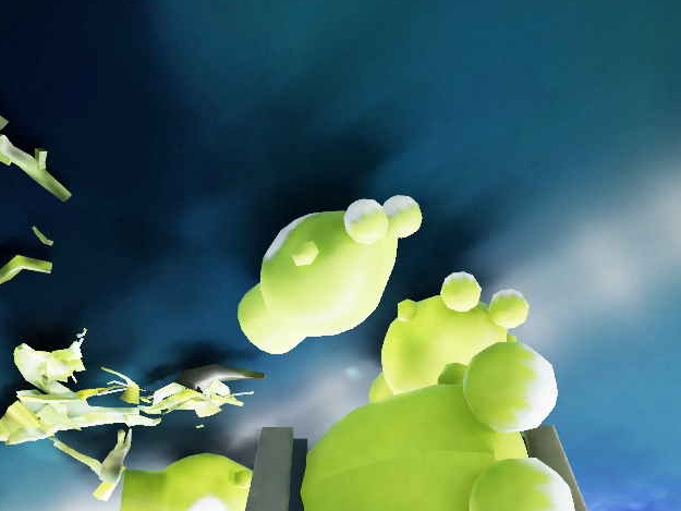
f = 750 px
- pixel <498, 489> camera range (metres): 0.075
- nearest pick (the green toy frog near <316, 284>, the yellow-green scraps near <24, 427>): green toy frog
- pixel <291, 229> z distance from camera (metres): 0.191
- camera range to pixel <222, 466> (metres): 0.250
